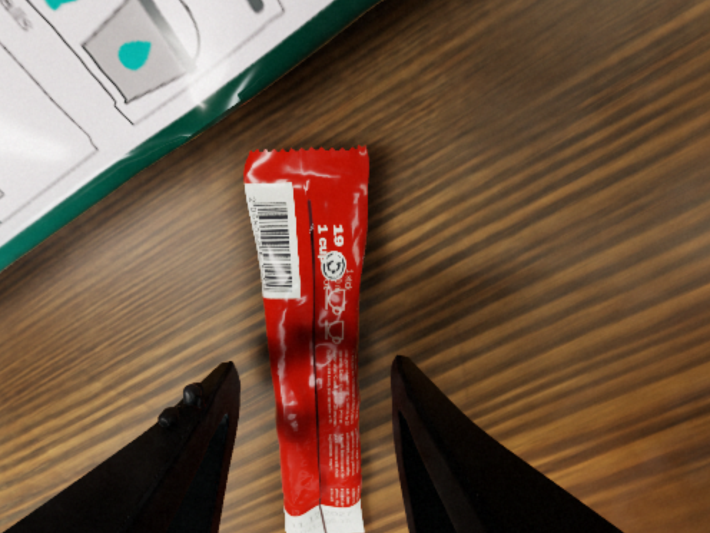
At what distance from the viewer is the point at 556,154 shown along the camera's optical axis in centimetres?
9.5

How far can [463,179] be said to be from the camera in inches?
3.73

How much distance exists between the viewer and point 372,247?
0.098 m

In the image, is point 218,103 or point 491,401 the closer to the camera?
point 218,103

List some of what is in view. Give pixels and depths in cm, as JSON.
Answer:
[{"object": "red packet", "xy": [322, 189], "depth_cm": 8.1}]

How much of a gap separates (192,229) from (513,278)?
10.0 centimetres

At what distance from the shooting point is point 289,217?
0.081m

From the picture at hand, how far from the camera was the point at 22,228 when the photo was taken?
6.6 centimetres

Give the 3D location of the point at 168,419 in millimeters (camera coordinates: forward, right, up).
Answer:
(57, -37, -30)

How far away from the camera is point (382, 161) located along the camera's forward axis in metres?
0.091

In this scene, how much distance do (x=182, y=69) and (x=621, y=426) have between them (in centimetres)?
17.8

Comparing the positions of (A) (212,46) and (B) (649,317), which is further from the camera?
(B) (649,317)

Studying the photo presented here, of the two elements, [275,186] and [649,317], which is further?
[649,317]

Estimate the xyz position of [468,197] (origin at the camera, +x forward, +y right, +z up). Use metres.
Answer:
(0.096, 0.032, 0.020)

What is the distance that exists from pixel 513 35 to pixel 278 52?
0.061 metres

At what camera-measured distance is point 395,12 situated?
0.266 feet

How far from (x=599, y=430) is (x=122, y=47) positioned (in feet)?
0.603

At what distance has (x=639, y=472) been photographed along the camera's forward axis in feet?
0.442
